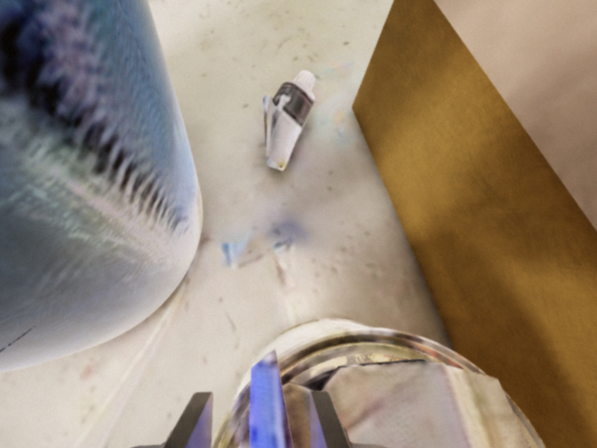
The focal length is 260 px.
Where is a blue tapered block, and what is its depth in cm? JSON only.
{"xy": [266, 399], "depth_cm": 10.5}
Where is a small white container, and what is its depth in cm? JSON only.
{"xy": [282, 113], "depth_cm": 21.9}
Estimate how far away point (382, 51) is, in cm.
18.4
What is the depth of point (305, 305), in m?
0.209
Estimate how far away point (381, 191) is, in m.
0.231
